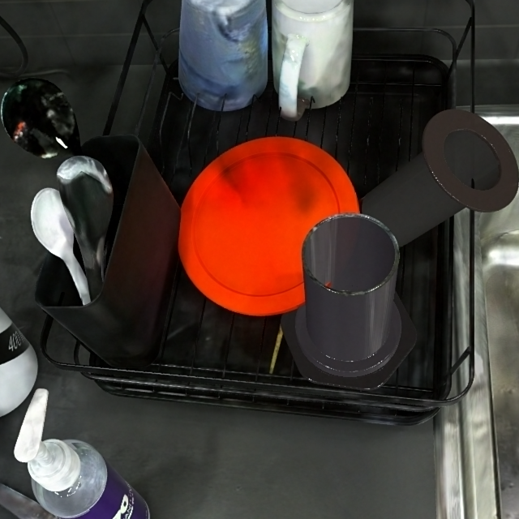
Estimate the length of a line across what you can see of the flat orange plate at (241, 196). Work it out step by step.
Physical span ≈ 15.6 cm
Edge pixels: (213, 301), (309, 142)
Span in the image = √((309 − 213)² + (301 − 142)²) = 186 px
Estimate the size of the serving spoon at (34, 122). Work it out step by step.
Physical span ≈ 5.2 cm
Edge pixels: (5, 131), (73, 111)
Span in the image = √((73 − 5)² + (131 − 111)²) = 71 px
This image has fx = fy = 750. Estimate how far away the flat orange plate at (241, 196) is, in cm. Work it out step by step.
Depth = focal length × physical span ÷ span in the image = 750 × 15.6 ÷ 186 = 62.9 cm
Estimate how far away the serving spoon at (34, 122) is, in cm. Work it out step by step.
Depth = focal length × physical span ÷ span in the image = 750 × 5.2 ÷ 71 = 54.9 cm
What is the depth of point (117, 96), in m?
0.659
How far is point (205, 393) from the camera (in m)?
0.614
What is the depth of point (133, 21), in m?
0.794
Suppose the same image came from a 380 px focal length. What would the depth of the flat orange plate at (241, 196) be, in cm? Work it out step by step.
Depth = focal length × physical span ÷ span in the image = 380 × 15.6 ÷ 186 = 31.9 cm
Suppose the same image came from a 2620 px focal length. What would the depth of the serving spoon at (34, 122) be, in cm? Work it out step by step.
Depth = focal length × physical span ÷ span in the image = 2620 × 5.2 ÷ 71 = 191.9 cm
